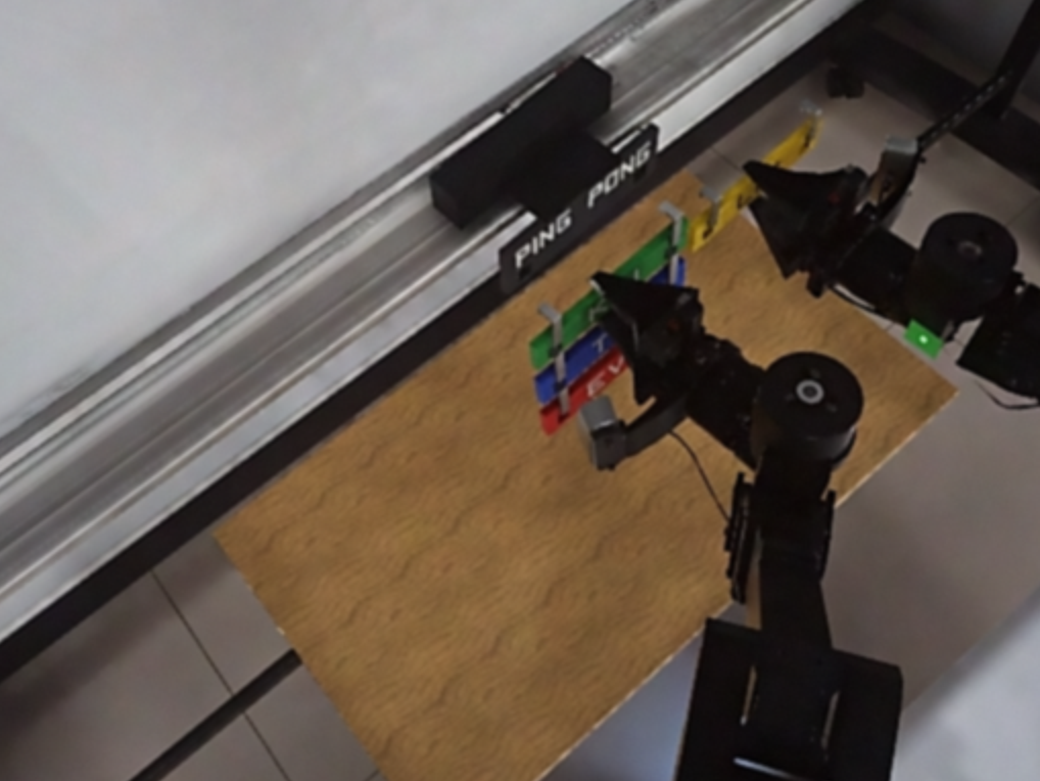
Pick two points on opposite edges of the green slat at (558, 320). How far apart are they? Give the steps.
Physical span ≈ 6.7 cm
Edge pixels: (529, 346), (595, 290)
Apparent span = √((595 - 529)² + (346 - 290)²) = 87 px
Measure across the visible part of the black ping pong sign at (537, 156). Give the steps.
Physical span ≈ 10.7 cm
Edge pixels: (504, 116), (592, 223)
Apparent span = √((592 - 504)² + (223 - 116)²) = 139 px
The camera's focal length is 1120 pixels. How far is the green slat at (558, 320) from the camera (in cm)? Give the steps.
Depth = focal length · physical span / apparent span = 1120 · 6.7 / 87 = 86.3 cm
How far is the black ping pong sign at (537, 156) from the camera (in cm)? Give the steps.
Depth = focal length · physical span / apparent span = 1120 · 10.7 / 139 = 86.2 cm
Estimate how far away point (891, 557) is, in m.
1.612
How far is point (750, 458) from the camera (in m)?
0.762
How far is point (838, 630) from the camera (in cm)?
156.8
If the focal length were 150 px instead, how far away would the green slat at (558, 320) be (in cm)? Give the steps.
Depth = focal length · physical span / apparent span = 150 · 6.7 / 87 = 11.6 cm
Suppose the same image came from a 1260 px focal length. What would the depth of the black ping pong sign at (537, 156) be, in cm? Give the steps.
Depth = focal length · physical span / apparent span = 1260 · 10.7 / 139 = 97.0 cm
